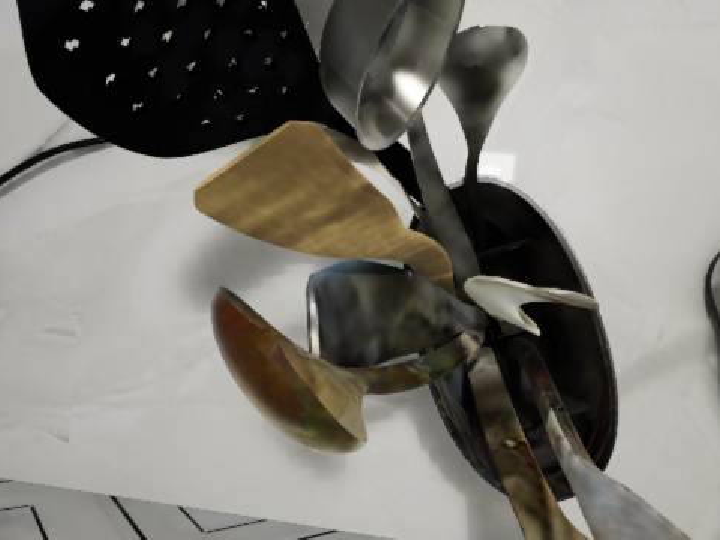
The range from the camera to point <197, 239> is 51.0 centimetres.
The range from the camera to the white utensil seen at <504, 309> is 32.1 centimetres.
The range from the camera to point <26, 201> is 53.1 centimetres.
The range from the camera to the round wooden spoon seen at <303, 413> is 18.2 centimetres.
